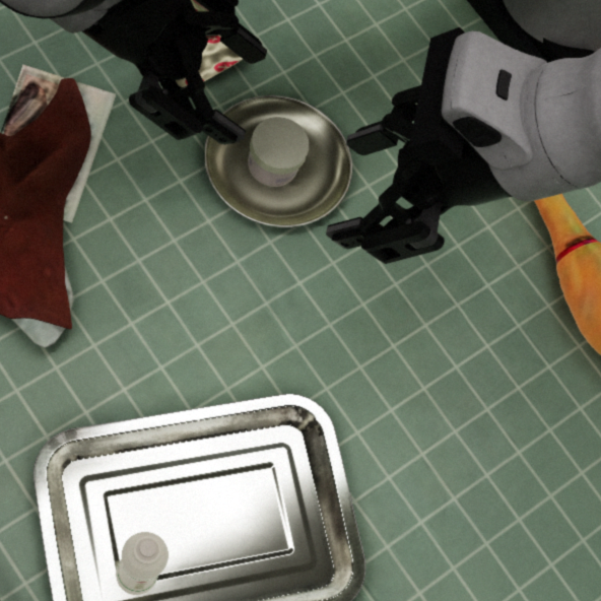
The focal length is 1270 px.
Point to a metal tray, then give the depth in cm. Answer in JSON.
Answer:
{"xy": [265, 483], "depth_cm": 107.9}

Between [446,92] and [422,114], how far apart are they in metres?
0.028

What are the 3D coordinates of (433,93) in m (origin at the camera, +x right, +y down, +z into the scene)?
(0.089, -0.138, 0.856)

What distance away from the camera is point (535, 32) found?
1.294 m

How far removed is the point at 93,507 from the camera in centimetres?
104.2

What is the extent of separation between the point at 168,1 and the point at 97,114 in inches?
10.28

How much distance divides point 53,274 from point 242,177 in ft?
0.683

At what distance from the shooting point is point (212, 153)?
118.1cm

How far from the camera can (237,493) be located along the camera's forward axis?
107.1 centimetres

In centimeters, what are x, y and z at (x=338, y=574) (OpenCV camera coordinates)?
(3.2, 22.9, 105.8)

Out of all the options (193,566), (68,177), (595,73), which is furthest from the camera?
(68,177)

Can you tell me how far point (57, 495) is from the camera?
1032mm

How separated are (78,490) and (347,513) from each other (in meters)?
0.225

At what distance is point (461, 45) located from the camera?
843mm

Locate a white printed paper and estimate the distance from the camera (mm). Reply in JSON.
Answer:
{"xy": [38, 90], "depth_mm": 1175}

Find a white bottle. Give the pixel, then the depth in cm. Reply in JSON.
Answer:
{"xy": [139, 583], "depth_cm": 97.1}

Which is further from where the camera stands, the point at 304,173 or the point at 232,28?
the point at 304,173

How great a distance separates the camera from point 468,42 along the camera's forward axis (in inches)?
33.10

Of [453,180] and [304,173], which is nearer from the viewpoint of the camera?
[453,180]

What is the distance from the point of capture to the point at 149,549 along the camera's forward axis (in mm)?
922
